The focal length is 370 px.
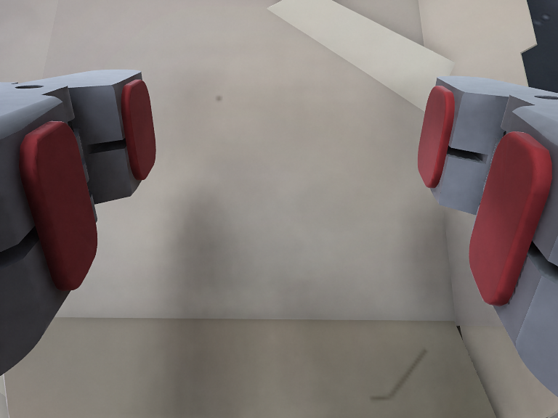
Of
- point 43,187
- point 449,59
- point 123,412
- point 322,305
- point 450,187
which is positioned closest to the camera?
point 43,187

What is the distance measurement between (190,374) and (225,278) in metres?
0.048

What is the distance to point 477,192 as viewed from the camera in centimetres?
10.7

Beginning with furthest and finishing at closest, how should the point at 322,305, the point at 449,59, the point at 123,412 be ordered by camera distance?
the point at 449,59 > the point at 322,305 > the point at 123,412

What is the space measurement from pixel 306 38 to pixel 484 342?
20.0 cm

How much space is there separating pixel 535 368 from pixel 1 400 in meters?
0.231

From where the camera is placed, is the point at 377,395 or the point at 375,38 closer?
the point at 377,395

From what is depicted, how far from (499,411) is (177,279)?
160 mm

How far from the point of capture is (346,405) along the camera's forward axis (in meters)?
0.157

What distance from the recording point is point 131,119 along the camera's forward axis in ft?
0.364

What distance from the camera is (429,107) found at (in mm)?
129

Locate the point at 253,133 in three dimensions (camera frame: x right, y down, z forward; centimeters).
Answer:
(-1.5, -4.4, 21.7)

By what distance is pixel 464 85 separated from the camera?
113 mm

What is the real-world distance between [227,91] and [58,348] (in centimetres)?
16.4

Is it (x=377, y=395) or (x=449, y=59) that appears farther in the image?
(x=449, y=59)

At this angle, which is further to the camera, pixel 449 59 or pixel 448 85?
pixel 449 59

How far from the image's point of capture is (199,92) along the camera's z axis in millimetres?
224

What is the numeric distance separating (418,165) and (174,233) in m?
0.129

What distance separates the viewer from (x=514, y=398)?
0.514 feet

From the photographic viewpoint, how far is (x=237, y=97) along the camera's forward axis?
22.4 cm

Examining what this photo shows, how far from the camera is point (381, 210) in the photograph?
0.673 feet

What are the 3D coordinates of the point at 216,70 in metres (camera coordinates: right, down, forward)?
(-0.038, -0.086, 0.229)

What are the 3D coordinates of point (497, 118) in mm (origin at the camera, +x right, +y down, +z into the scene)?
(58, -24, 98)
